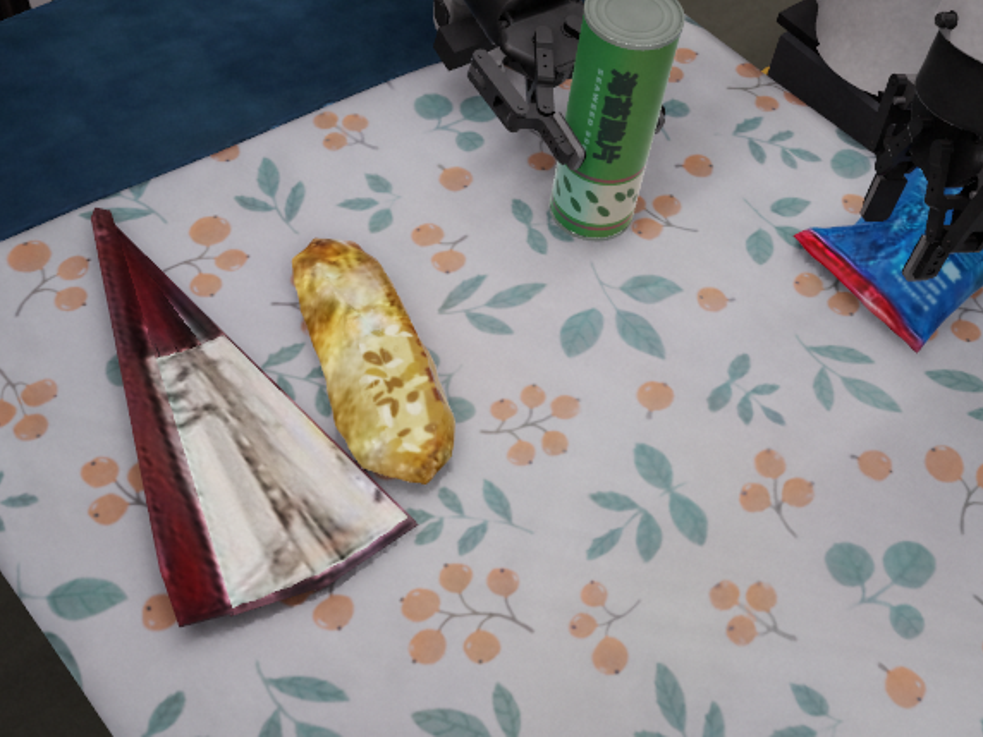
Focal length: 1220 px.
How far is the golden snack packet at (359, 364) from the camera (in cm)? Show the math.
Real size ≈ 6.9 cm
Edge pixels: (325, 377), (422, 342)
Size in pixels = √((422 - 325)² + (377 - 342)²) = 103 px
Distance from the camera = focal length · real size / size in pixels = 1220 · 6.9 / 103 = 81.7 cm
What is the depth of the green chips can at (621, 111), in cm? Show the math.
Real size ≈ 6.4 cm
Edge pixels: (567, 102), (657, 118)
Size in pixels = √((657 - 567)² + (118 - 102)²) = 91 px
Distance from the camera = focal length · real size / size in pixels = 1220 · 6.4 / 91 = 85.8 cm
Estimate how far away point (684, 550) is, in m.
0.783
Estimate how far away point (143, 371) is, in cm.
80.2
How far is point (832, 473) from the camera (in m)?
0.828
